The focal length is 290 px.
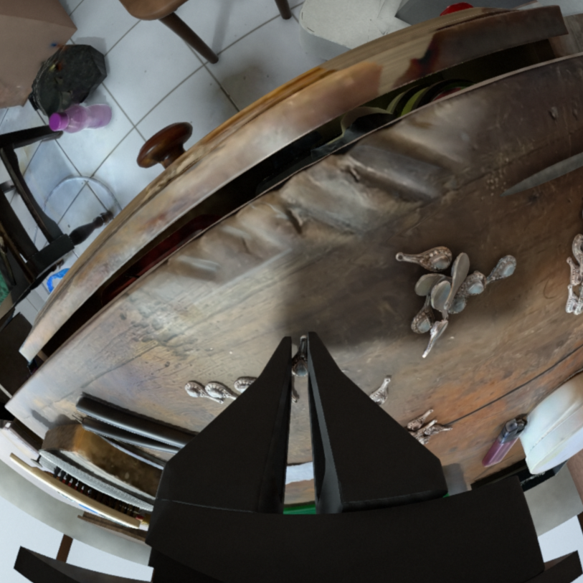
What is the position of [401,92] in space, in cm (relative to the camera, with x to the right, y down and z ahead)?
(10.2, -18.4, 21.0)

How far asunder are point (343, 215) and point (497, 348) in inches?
4.48

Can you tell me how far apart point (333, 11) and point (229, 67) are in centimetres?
38.0

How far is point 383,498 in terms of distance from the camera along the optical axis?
0.117 ft

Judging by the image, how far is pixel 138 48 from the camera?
1.942 ft

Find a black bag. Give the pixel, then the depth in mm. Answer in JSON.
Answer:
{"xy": [87, 69], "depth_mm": 535}

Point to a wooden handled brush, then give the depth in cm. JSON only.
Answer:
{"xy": [114, 504], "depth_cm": 21.4}

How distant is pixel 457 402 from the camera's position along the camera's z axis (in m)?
0.152

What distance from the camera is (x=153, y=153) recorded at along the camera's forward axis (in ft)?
0.531

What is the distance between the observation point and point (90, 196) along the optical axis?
0.866 m

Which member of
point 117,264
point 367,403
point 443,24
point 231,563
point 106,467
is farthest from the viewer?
point 106,467

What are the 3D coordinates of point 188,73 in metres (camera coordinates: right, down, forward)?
(-0.308, -0.653, 0.658)

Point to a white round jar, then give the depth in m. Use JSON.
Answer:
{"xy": [553, 414], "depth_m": 0.141}

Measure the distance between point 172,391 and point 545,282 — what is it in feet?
0.681

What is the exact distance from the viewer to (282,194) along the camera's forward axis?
3.82 inches

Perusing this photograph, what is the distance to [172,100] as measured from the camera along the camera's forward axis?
0.703 metres

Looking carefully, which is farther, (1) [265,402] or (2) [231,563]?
(1) [265,402]

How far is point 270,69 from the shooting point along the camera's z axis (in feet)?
2.165

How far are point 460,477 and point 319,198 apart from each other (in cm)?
32.8

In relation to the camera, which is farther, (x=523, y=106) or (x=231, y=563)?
(x=523, y=106)
